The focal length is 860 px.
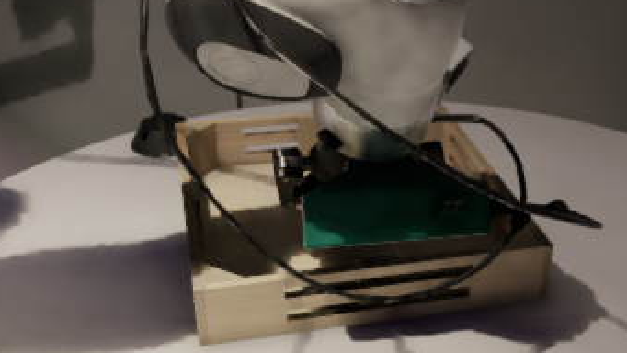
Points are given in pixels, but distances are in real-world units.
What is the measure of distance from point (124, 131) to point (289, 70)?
110.5 centimetres

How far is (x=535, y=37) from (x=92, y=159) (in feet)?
2.323

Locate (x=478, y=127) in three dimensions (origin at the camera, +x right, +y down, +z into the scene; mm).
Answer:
(193, -57, 996)

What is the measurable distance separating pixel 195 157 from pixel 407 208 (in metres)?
0.336

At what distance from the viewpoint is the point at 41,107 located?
1594mm

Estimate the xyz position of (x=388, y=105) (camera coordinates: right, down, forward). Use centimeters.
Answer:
(4.9, -4.5, 55.4)

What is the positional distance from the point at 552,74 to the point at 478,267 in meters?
0.837

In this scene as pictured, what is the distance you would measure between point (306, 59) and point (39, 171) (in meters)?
0.494

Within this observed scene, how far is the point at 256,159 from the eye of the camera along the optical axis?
0.915 metres

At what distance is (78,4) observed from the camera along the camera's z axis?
148.2cm

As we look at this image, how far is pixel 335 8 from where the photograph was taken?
0.489m

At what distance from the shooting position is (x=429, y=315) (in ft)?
2.226

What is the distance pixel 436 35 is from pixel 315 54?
0.071 meters

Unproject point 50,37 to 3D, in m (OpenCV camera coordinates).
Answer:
(-0.440, -0.233, 1.524)

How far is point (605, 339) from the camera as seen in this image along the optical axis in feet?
2.113

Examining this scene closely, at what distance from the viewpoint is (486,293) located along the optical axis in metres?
0.680

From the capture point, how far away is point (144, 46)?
1.606 ft

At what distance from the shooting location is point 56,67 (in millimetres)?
1548
